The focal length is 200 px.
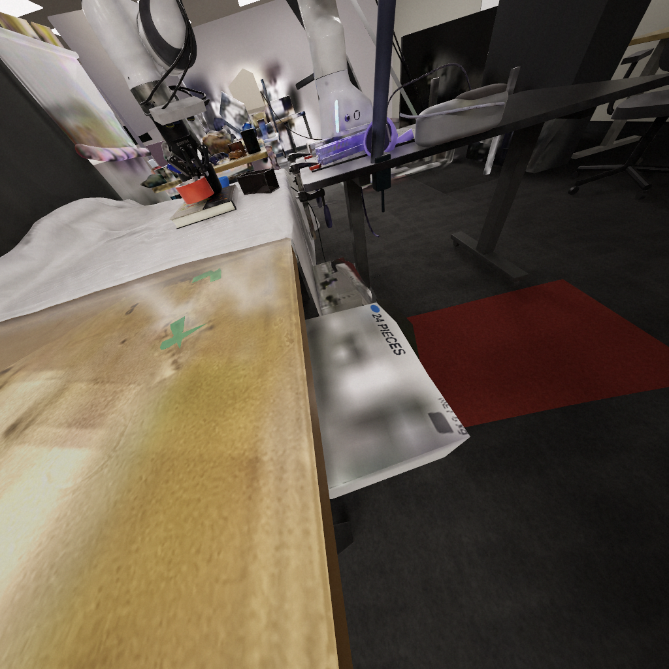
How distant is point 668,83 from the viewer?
0.603 m

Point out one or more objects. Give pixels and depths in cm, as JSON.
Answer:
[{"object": "red tape roll", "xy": [196, 193], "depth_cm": 65.4}, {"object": "black open box", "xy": [268, 178], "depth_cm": 72.9}, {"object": "book", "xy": [206, 210], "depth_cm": 68.0}]

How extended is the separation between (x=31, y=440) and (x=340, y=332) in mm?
516

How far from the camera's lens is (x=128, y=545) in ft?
0.484

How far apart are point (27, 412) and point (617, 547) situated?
1.245m

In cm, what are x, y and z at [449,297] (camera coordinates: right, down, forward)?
(68.4, -22.0, 121.8)

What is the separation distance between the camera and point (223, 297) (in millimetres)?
344

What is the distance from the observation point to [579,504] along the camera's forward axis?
592mm

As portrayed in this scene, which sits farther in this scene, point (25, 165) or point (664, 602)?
point (25, 165)

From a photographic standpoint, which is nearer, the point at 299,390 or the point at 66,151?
the point at 299,390

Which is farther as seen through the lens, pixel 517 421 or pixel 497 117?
pixel 517 421

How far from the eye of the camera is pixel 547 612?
49.2cm

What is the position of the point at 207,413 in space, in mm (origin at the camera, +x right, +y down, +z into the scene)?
(-128, 79, 205)

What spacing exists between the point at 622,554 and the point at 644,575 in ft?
0.128

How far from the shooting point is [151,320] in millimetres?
343

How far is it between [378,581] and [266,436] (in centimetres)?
74.8

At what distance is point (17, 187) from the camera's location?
71.8 cm

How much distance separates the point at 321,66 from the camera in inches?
24.73
